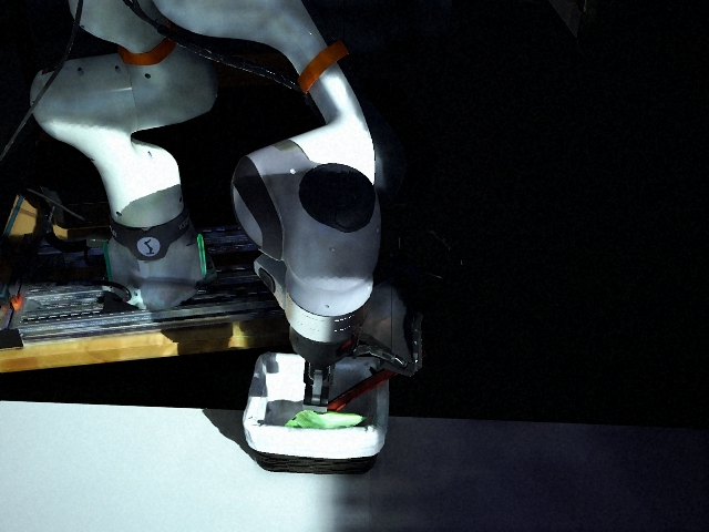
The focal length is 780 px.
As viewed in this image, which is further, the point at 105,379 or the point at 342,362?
the point at 105,379

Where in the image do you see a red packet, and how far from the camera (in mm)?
(342, 397), 1051 mm

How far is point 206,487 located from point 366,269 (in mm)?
458

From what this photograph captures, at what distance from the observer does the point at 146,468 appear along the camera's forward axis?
40.94 inches

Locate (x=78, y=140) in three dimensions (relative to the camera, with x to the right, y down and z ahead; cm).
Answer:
(-37.7, -17.1, 106.2)

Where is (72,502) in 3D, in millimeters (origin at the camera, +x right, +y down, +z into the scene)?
(-359, 301, 993)

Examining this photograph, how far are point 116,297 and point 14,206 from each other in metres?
0.464

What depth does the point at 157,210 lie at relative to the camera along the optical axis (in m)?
1.159

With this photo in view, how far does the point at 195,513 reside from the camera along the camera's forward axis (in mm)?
983

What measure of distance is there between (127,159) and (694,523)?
0.893 meters

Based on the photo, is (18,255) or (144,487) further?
(18,255)

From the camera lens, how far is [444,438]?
1.093m

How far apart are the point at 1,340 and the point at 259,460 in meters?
0.480

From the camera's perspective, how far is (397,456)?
106.5 cm

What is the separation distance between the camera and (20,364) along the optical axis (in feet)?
3.994

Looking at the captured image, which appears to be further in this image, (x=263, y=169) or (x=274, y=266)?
(x=274, y=266)

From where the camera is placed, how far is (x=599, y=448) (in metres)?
1.084

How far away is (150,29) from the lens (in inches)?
39.42
